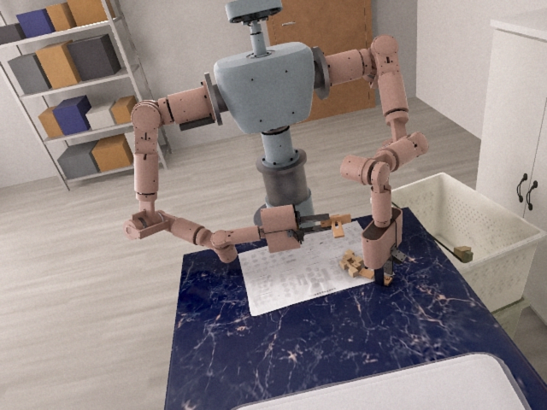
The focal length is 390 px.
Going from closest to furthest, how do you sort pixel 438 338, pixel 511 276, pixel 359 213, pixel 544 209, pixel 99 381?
1. pixel 438 338
2. pixel 511 276
3. pixel 544 209
4. pixel 99 381
5. pixel 359 213

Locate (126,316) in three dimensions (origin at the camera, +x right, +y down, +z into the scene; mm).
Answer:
(-846, 644, 2245)

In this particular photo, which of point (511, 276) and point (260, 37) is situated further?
point (511, 276)

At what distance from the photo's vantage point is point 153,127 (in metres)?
1.173

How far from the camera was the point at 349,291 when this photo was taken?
3.557ft

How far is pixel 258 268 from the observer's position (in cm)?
122.9

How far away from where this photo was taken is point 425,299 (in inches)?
39.94

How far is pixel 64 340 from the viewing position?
7.142ft

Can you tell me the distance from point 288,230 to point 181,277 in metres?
0.402

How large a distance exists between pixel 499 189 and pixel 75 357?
230.6cm

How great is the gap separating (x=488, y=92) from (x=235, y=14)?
4.271 ft

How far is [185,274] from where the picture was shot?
1.274 m

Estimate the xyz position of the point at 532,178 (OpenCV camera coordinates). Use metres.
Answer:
(1.059, -0.107, 1.592)

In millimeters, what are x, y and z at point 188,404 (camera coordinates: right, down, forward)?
(-194, 456, 889)

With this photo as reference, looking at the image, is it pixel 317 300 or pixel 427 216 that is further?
pixel 427 216

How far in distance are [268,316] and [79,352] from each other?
152.9 centimetres

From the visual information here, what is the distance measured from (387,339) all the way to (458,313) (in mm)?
193

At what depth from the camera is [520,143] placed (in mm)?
1617

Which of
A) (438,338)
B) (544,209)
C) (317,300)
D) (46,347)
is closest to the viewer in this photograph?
(438,338)

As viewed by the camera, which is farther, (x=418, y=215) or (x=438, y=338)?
(x=418, y=215)

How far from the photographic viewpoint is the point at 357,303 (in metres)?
1.043

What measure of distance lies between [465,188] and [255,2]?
43.15 inches

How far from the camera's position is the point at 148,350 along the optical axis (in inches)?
79.07
